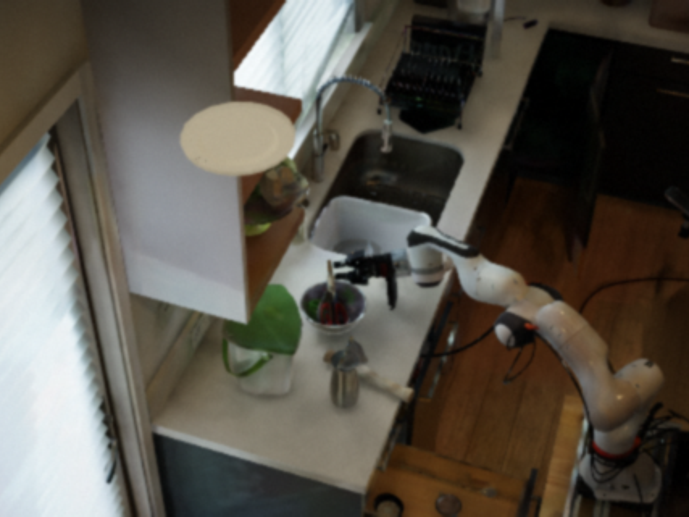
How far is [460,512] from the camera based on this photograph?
331.2 cm

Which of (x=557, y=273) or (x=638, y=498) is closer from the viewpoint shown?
(x=638, y=498)

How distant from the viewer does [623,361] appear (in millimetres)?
4554

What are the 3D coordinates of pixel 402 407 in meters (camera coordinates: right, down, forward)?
(0.178, 0.457, 3.484)

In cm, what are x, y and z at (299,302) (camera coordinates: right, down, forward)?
(-13.9, 13.6, 348.9)

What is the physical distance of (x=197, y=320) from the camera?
330.0cm

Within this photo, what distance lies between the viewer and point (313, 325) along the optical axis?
3350 millimetres

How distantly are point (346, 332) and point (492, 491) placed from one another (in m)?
0.638

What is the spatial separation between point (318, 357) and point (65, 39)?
4.558ft

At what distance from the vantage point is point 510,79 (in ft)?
14.348

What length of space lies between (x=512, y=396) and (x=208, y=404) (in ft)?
5.256

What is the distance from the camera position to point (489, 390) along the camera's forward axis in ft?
14.550

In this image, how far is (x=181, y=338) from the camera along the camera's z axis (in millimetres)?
3232

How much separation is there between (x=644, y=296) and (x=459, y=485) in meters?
1.787

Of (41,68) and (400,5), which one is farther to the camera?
(400,5)

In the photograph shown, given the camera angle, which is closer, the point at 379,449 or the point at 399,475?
the point at 379,449

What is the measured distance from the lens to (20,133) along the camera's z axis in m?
2.126

